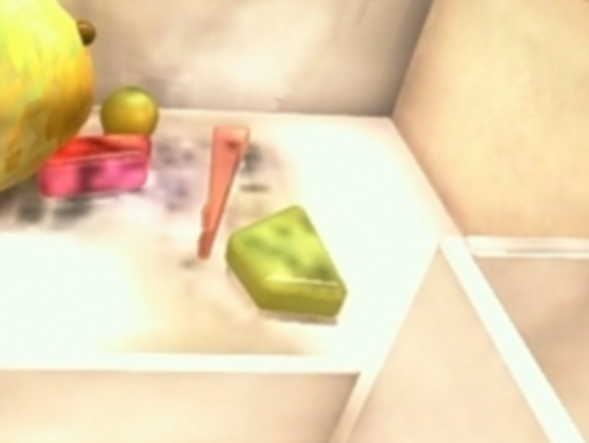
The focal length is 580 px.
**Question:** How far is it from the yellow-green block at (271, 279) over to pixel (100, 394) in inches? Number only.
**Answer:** 1.4

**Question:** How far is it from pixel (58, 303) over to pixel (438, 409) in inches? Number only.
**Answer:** 2.4

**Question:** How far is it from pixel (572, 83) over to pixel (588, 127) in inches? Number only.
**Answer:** 0.3

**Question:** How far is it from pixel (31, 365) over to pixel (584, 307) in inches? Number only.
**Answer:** 2.1

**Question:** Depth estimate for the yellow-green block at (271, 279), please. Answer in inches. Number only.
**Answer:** 3.7

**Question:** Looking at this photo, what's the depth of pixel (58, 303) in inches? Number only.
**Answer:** 3.6

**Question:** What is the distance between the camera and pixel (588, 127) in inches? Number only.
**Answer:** 3.7

